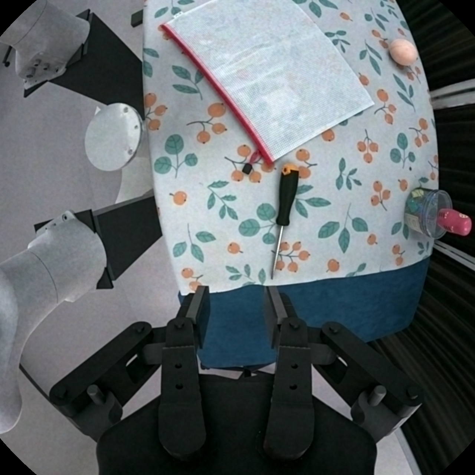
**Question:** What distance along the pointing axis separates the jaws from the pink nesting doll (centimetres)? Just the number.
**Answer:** 9.8

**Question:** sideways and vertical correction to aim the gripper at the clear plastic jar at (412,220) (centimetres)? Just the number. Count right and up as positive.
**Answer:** (34.8, 1.9)

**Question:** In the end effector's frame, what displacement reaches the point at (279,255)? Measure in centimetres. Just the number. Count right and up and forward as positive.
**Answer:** (7.5, -5.7, 23.6)

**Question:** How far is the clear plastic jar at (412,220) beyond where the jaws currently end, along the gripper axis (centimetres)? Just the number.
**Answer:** 20.8

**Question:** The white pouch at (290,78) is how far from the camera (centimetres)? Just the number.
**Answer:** 27.8

